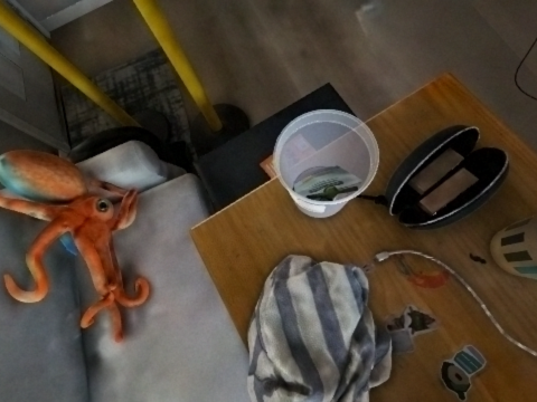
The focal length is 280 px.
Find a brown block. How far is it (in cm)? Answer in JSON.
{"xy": [464, 176], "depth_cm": 38.7}
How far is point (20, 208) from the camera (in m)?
0.852
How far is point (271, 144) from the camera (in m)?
1.068
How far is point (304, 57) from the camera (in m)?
1.622
